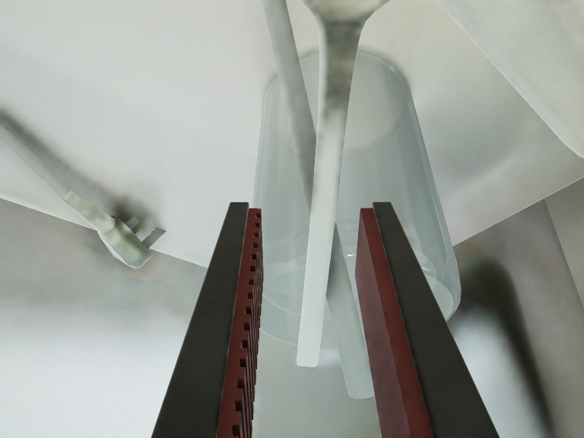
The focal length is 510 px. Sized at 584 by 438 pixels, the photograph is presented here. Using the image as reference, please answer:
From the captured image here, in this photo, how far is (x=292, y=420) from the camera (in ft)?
1.200

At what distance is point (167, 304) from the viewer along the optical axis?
1.143ft

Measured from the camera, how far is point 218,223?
1.085ft

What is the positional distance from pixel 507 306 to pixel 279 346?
37.3 cm

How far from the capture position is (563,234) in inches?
33.39

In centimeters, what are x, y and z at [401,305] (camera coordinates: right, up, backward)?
(2.0, -1.6, -9.2)

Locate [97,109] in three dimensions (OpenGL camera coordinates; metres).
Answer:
(-0.095, 0.054, -0.250)

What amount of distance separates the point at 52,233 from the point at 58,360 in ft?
0.265

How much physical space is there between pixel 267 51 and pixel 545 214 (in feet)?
2.586

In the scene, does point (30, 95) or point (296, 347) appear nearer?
point (30, 95)

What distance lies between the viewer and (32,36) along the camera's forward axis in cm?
21.6

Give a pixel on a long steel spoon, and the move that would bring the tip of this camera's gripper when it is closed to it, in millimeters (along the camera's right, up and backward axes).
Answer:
(347,25), offset (5, 40, 41)

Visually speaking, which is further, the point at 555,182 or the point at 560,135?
the point at 555,182

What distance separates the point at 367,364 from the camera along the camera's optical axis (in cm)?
16.9

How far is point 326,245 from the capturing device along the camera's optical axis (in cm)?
12.7

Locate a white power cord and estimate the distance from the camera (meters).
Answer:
[107, 231], 0.308 meters

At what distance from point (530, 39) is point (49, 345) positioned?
28.7 cm

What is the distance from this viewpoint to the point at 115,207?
0.316 metres

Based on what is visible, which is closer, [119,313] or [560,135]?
[560,135]
